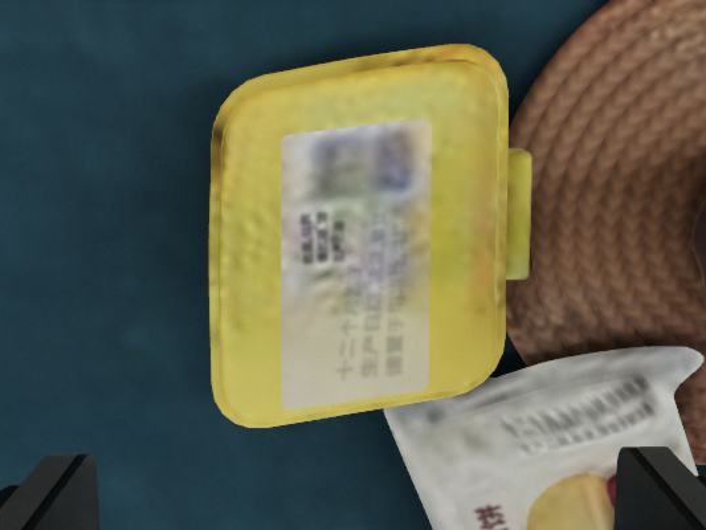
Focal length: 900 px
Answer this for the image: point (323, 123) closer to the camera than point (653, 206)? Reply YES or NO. YES
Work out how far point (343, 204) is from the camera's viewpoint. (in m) 0.224 m
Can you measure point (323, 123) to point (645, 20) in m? 0.101 m
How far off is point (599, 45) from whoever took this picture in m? 0.254 m
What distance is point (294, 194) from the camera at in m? 0.223 m
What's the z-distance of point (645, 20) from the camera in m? 0.253 m
